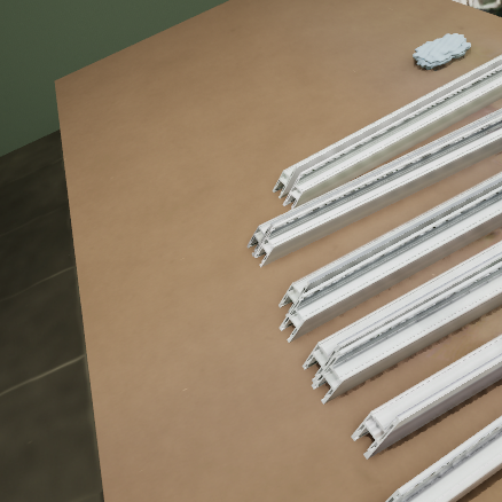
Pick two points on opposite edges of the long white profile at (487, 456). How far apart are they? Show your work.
Real span ~ 4.9 cm
Opposite edges: (472, 436), (497, 470)
Span in the image = sqrt((497 - 472)**2 + (470 - 436)**2) = 42 px
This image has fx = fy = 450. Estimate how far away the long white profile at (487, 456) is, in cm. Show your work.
Distance = focal length * real span / span in the image = 450 * 4.9 / 42 = 52.5 cm
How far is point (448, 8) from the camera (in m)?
1.263
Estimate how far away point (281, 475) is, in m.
0.600
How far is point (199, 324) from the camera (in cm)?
80.3
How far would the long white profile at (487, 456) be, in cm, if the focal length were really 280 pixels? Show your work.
Distance = focal length * real span / span in the image = 280 * 4.9 / 42 = 32.7 cm
